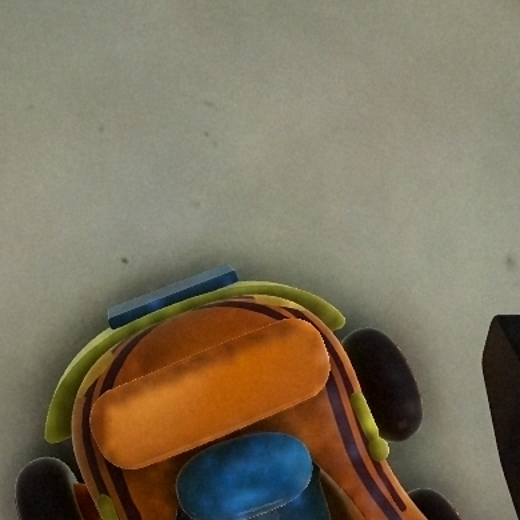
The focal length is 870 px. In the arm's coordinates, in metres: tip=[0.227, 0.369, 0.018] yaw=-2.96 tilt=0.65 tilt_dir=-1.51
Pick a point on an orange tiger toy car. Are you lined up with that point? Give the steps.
Orange tiger toy car: pixel (224, 510)
Where the gripper would land if lowered vertically: (183, 300)
Gap right in the image ≈ 0.007 m
Gap up in the image ≈ -0.039 m
Image right, in the arm's axes = (cos(yaw), sin(yaw)) = (cos(-2.96), sin(-2.96)) = (-0.984, -0.181)
Image up, in the arm's axes = (-sin(yaw), cos(yaw)) = (0.181, -0.984)
Move = gap right × image right + gap up × image up = 0.007 × (-0.984, -0.181) + (-0.039) × (0.181, -0.984) = (-0.014, 0.037) m
Target = tip + move = (0.227, 0.369) + (-0.014, 0.037) = (0.213, 0.406) m
Distance to move = √((-0.014)² + 0.037²) = 0.040 m
Lined up (within 0.02 m)? 0.040 ≥ 0.02, so no
